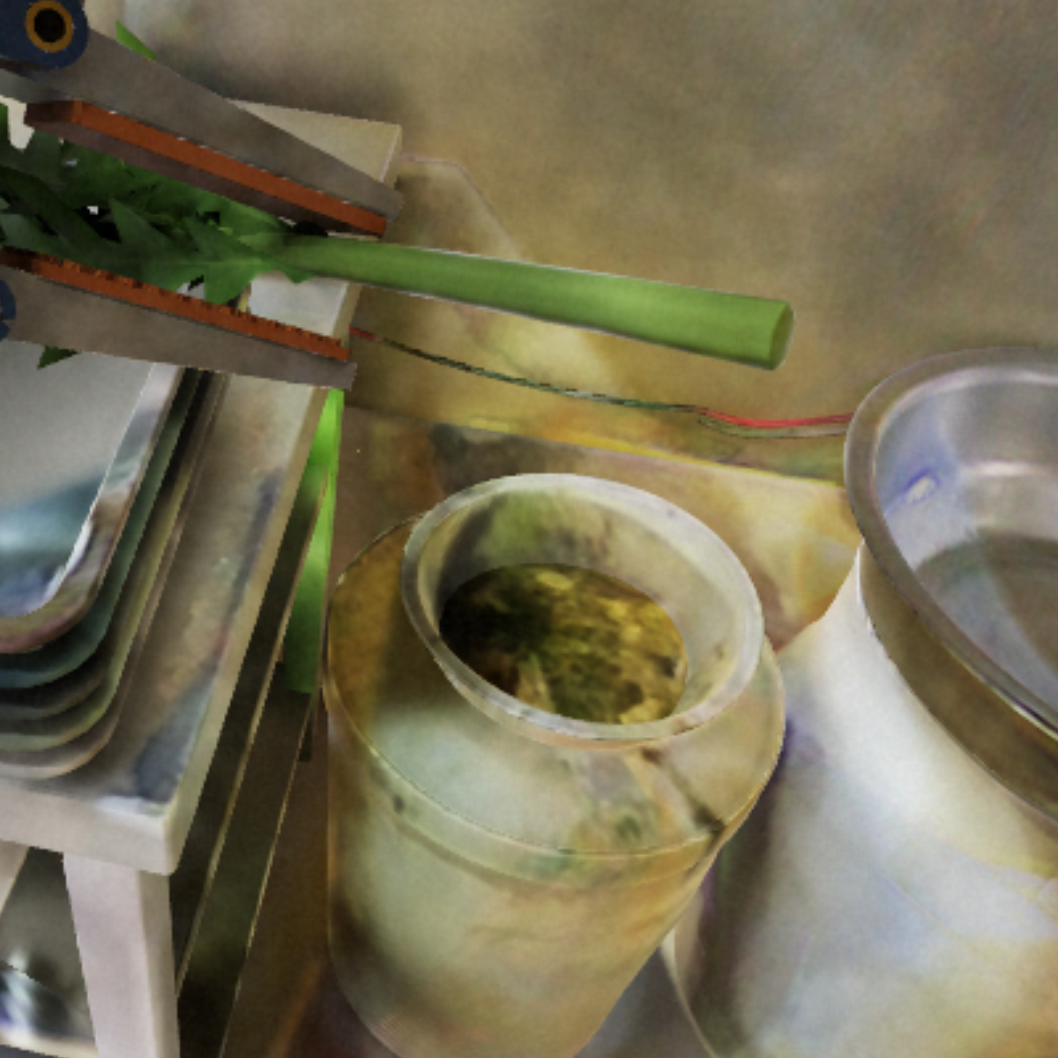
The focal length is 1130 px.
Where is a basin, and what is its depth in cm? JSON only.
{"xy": [718, 607], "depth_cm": 88.8}
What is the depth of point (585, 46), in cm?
87.3
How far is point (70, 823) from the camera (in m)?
0.44
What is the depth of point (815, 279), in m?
0.96
